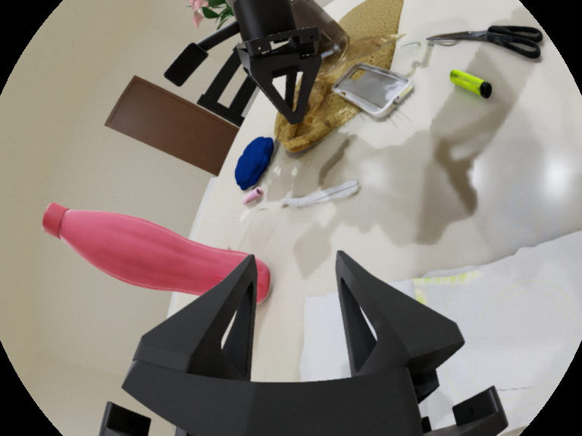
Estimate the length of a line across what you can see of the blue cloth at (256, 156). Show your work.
Actual span ≈ 12.3 cm
Edge pixels: (238, 186), (269, 137)
Span in the image = √((269 - 238)² + (186 - 137)²) = 58 px
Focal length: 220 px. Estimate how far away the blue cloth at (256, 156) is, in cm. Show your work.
Distance = focal length × actual span / span in the image = 220 × 12.3 / 58 = 46.7 cm
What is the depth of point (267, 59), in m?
0.150
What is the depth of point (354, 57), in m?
0.320
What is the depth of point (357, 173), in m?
0.238
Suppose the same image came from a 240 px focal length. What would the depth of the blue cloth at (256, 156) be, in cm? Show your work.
Distance = focal length × actual span / span in the image = 240 × 12.3 / 58 = 50.9 cm
